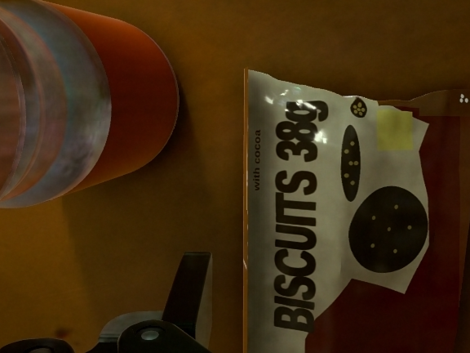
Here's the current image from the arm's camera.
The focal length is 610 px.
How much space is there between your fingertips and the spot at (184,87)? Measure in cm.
Approximately 8.8 cm.
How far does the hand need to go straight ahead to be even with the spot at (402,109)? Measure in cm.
Approximately 2.0 cm.
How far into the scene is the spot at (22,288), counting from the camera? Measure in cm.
Approximately 22.7 cm.
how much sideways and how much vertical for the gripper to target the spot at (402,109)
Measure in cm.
1.3 cm to the right / 4.2 cm up.
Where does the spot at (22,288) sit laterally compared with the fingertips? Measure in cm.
12.0 cm to the left.
